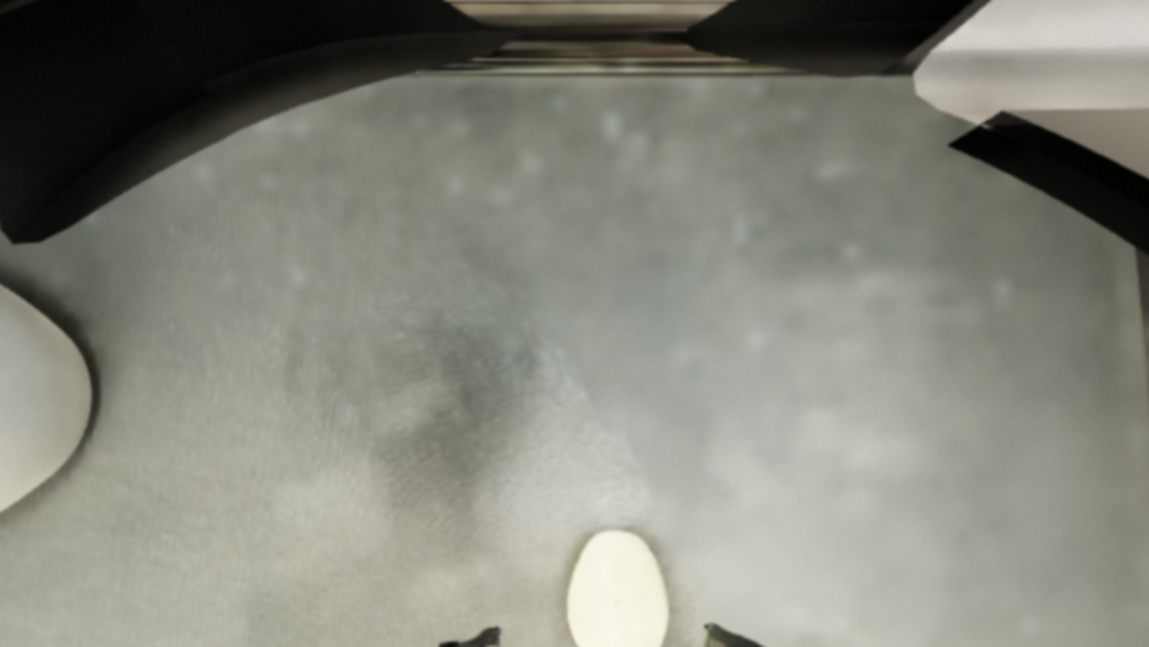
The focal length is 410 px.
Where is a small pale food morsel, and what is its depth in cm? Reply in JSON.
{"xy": [635, 625], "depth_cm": 15.3}
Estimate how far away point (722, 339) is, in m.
0.167
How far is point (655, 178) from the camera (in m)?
0.171
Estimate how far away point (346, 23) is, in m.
0.013
